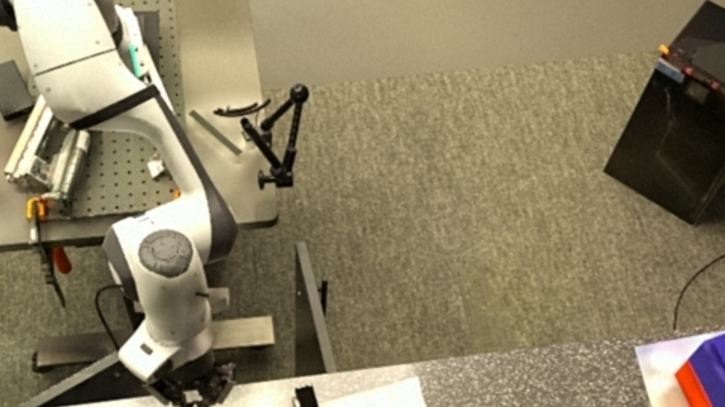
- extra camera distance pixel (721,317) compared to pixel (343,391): 4 feet
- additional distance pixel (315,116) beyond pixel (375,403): 5 feet
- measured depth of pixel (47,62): 4 feet
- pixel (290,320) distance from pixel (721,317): 4 feet
